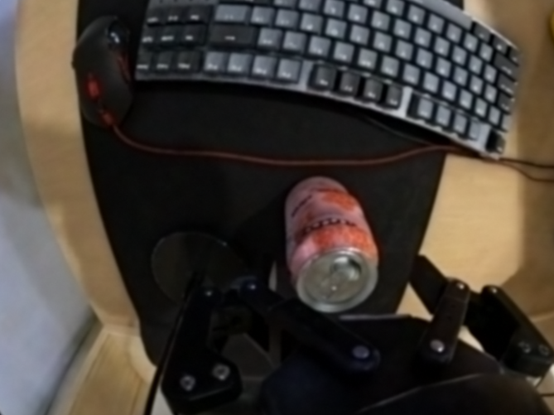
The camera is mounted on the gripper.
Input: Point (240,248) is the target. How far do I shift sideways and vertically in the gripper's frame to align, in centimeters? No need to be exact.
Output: Left by 9 centimeters, then down by 5 centimeters
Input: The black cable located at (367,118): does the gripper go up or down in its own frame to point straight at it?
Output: Up
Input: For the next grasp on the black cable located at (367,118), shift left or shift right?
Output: Right
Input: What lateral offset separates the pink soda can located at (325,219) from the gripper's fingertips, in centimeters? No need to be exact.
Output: Left by 1 centimeter
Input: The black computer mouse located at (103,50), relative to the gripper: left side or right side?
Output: Left
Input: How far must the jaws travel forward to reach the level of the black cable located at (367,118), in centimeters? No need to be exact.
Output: 9 centimeters
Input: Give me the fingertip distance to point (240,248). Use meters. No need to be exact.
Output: 0.16 meters
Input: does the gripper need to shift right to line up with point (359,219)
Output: Yep
